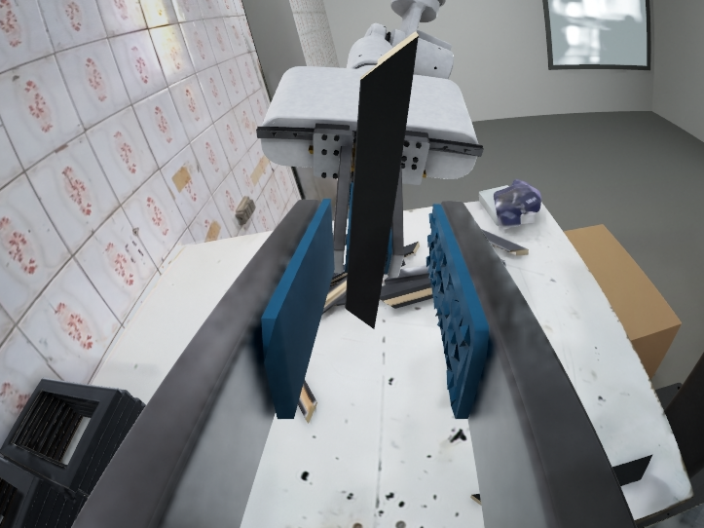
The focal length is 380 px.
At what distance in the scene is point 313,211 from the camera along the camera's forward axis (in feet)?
0.285

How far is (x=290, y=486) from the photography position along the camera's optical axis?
30.6cm

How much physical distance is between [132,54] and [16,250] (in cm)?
48.3

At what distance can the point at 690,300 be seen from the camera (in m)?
1.247

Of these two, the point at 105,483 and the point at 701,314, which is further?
the point at 701,314

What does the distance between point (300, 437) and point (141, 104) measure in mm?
697

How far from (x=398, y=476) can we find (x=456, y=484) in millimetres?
51

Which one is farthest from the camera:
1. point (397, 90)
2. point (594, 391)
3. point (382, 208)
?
point (594, 391)

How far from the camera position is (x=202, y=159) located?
87.8 cm

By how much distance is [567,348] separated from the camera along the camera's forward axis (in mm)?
356

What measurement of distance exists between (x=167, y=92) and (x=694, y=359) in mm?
1998

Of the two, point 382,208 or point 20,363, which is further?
point 20,363

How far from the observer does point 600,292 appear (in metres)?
0.403

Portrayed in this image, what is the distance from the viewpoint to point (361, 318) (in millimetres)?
225

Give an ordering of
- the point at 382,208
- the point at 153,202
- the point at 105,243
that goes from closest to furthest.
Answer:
the point at 382,208, the point at 105,243, the point at 153,202

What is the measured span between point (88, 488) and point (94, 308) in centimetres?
32.5

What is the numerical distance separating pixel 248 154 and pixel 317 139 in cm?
101.2

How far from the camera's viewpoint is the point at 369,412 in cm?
35.8

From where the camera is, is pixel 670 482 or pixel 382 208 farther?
pixel 670 482

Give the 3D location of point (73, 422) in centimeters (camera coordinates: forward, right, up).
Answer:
(39.1, -38.8, -22.2)

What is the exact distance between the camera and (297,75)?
28.1 cm

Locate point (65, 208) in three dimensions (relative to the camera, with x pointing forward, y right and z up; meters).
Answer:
(0.457, -0.440, 0.083)

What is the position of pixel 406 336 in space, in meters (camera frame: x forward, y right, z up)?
(0.431, 0.064, -0.085)
